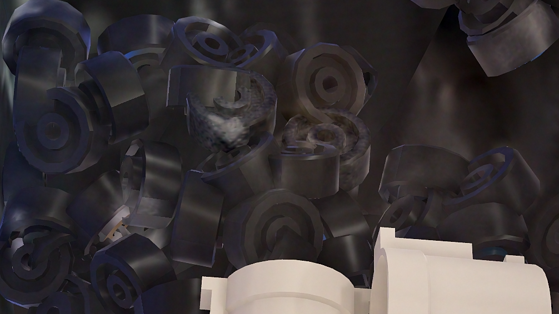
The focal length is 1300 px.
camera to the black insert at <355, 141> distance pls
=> about 412 millimeters
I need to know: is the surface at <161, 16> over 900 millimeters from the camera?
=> no
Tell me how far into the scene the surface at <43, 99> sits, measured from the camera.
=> about 414 millimeters
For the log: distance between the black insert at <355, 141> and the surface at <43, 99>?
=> about 101 millimeters
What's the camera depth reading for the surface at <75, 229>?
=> about 421 millimeters
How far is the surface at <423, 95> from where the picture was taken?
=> about 471 millimeters
